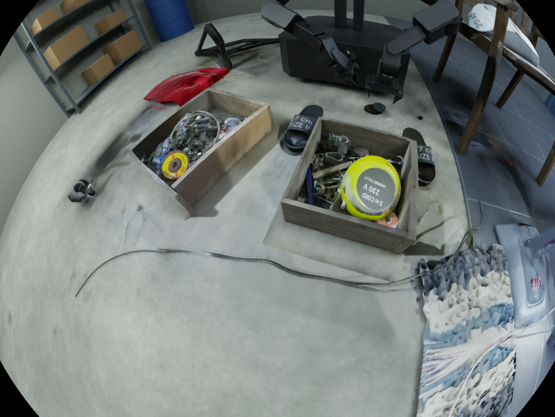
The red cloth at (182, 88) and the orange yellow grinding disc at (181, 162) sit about 65.3 centimeters from each other.
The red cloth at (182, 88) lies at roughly 102.7 centimeters from the camera.
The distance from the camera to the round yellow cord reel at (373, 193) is 51.7 centimeters.
